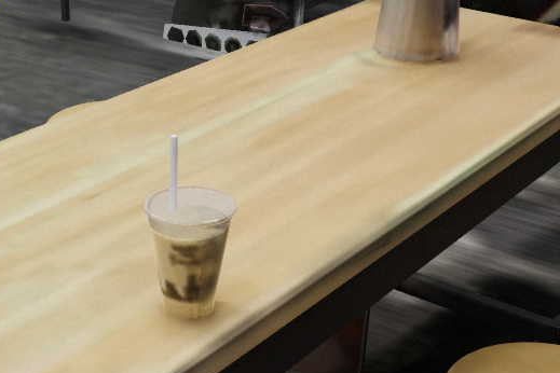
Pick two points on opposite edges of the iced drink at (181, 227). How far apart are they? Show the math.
Actual span ≈ 8.5 cm
Endpoints: (149, 220), (226, 238)
Span in pixels = sqrt((226 - 149)^2 + (238 - 220)^2) = 79 px
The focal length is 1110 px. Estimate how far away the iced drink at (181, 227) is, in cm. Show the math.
Distance = focal length * actual span / span in pixels = 1110 * 8.5 / 79 = 119.4 cm
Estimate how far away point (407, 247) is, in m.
1.523
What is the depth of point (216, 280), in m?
1.213
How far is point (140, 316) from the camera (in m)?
1.231
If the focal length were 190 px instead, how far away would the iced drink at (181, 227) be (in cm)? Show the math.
Distance = focal length * actual span / span in pixels = 190 * 8.5 / 79 = 20.4 cm
